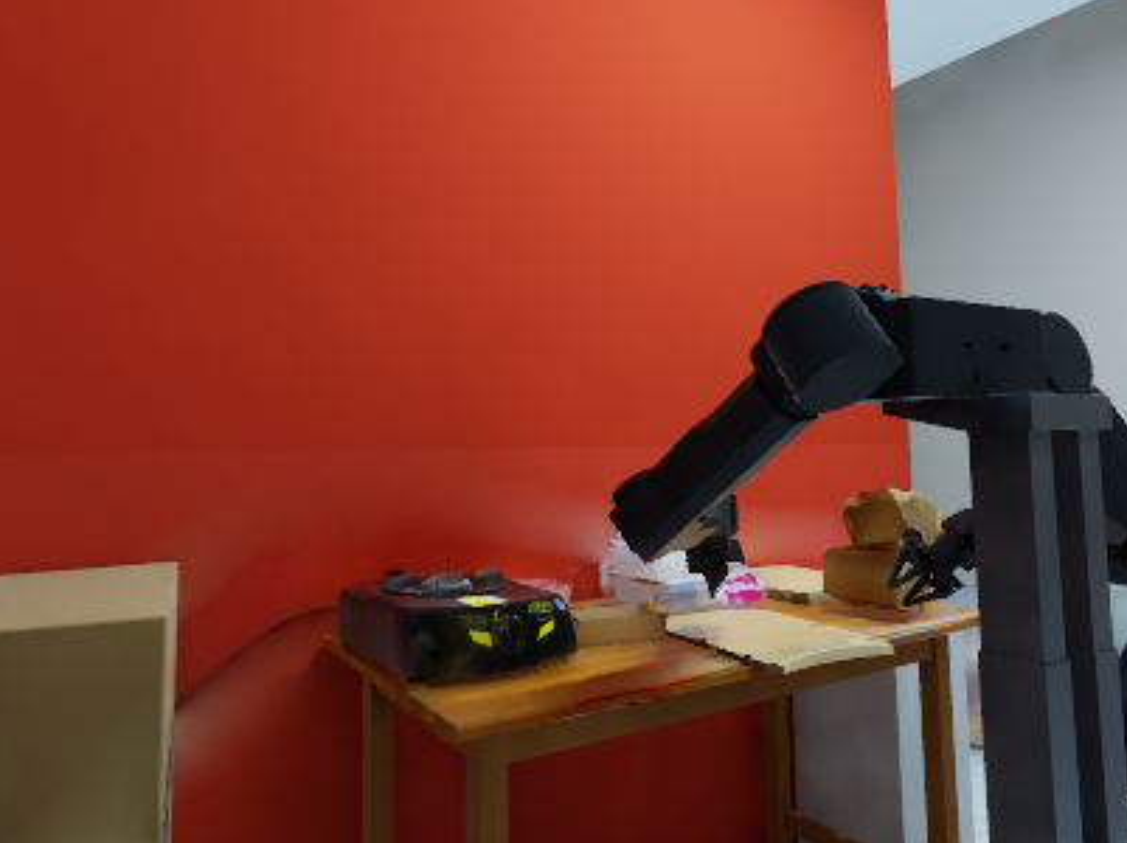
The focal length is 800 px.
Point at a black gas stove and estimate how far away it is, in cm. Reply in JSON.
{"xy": [515, 628], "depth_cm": 123.5}
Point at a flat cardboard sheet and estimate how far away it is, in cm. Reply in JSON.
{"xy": [768, 639], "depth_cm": 137.4}
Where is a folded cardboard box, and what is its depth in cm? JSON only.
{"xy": [883, 507], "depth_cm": 171.9}
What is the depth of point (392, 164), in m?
1.694
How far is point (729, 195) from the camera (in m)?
2.210
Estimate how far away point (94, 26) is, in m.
1.418
